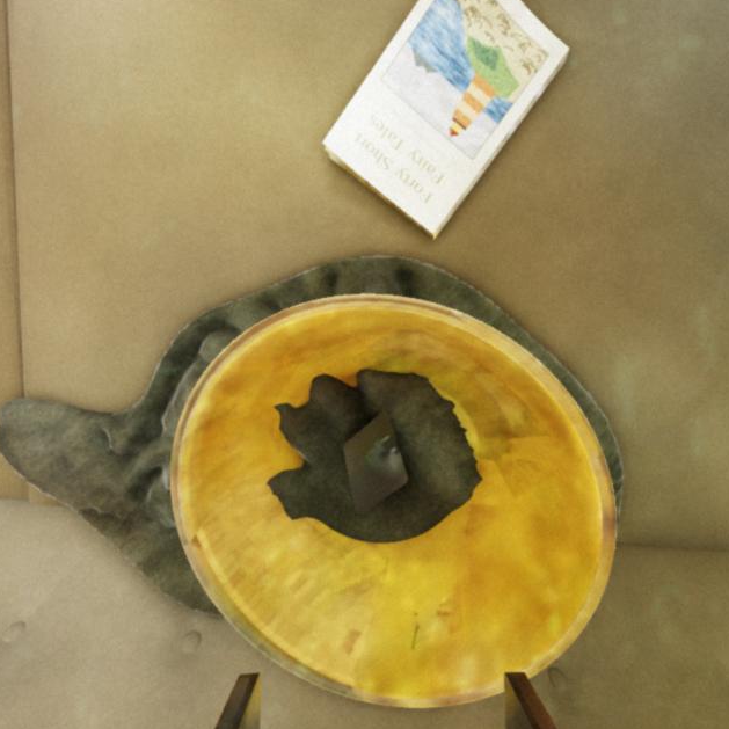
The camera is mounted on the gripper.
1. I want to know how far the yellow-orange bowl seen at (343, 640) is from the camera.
Maybe 34.0cm.
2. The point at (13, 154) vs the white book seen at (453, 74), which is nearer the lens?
Pretty sure it's the white book seen at (453, 74).
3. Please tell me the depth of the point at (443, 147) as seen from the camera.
Its depth is about 38.7cm.
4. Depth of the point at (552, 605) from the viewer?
28.6cm from the camera.
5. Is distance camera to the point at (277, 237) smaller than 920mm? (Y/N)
Y
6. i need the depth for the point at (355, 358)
The camera is 36.1cm from the point at (355, 358).
